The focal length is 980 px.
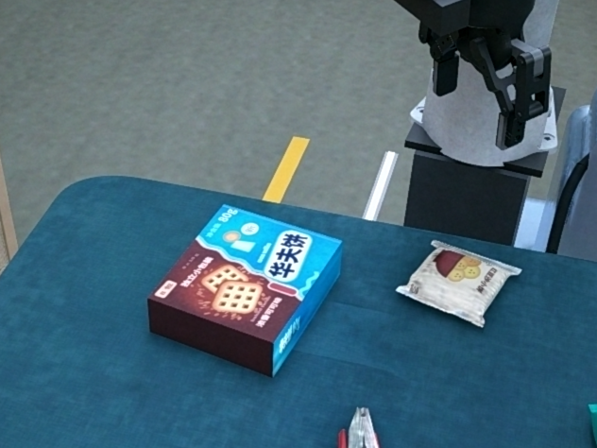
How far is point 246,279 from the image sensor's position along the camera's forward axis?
3.146ft

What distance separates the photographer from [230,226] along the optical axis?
1.021 meters

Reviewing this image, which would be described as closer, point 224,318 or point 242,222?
point 224,318

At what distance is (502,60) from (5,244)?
121.3 cm

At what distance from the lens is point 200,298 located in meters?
0.935

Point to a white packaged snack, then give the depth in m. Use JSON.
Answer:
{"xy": [461, 279], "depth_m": 1.005}

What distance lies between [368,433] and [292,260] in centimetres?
20.9

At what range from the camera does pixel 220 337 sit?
920 millimetres

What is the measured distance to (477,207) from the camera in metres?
1.240

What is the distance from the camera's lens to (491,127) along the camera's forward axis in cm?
117.8

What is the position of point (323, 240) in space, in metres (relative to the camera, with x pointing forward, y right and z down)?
(1.010, 0.026, 0.017)

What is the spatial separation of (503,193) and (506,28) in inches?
18.34

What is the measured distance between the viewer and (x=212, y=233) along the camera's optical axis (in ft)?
3.315

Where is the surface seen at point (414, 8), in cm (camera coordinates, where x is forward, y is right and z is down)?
(74.6, 8.7, -16.2)

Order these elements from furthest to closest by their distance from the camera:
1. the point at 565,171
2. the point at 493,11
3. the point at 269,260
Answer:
1. the point at 565,171
2. the point at 269,260
3. the point at 493,11

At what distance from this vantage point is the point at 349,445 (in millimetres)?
840

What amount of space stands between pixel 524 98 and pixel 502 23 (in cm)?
6.2

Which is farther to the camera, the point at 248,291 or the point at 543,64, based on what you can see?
the point at 248,291
